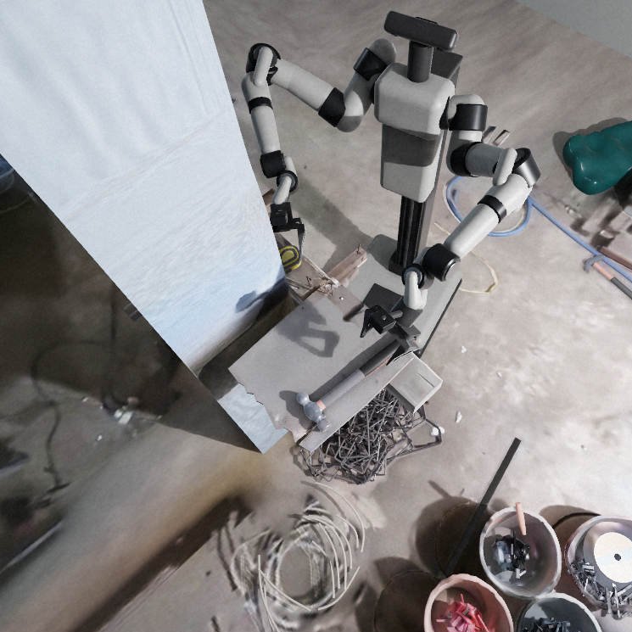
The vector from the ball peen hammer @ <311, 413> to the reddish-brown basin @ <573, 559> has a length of 133cm.
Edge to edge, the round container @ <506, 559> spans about 29cm.
